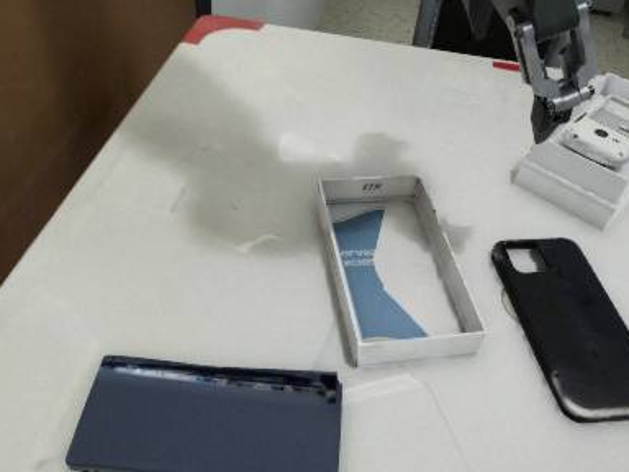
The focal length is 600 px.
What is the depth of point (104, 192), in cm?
51.2
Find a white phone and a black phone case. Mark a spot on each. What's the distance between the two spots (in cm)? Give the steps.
White phone: at (618, 145), depth ≈ 52.4 cm
Black phone case: at (597, 372), depth ≈ 40.1 cm
Gap in the image plane ≈ 18.8 cm
Depth gap = 52.4 − 40.1 = 12.3 cm
Straight-line distance = √(gap in the image plane² + depth gap²) = √(18.8² + 12.3²) = 22.5 cm
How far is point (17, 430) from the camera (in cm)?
35.8
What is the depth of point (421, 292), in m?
0.46
